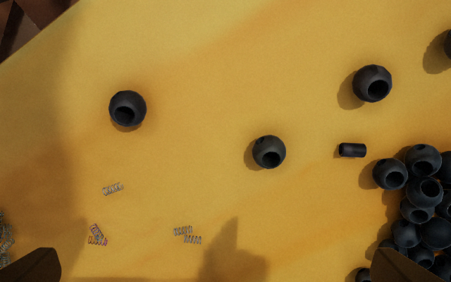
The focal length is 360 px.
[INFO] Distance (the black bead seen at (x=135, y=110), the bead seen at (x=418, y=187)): 15 centimetres
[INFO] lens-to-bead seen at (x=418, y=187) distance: 19 centimetres
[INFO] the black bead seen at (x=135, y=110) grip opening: 2 centimetres
